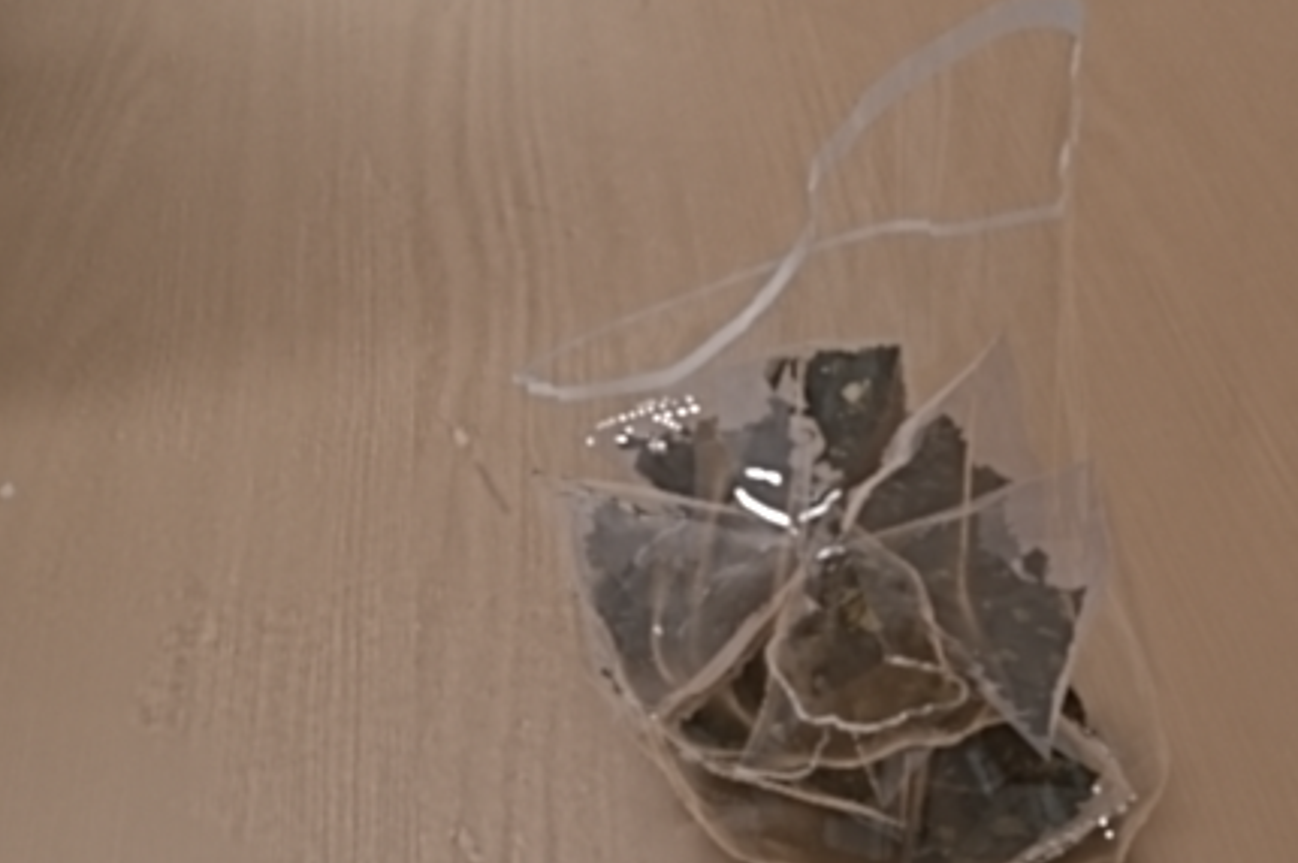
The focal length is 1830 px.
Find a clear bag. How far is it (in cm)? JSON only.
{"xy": [898, 487], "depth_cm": 25.0}
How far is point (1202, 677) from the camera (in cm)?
38.3
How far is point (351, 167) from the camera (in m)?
0.543
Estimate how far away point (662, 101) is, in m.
0.553
